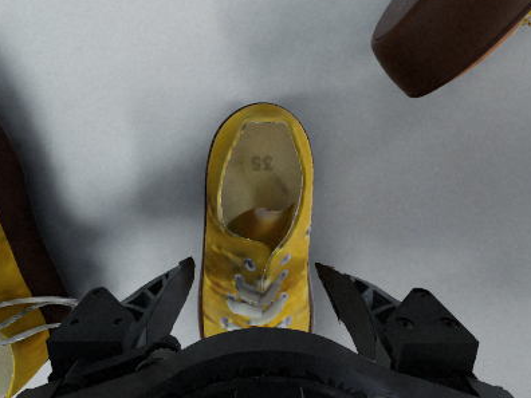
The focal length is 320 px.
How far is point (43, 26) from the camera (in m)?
0.20
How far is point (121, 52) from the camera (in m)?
0.20
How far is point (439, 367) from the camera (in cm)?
10.3
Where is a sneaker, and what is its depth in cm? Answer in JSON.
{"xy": [274, 203], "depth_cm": 21.2}
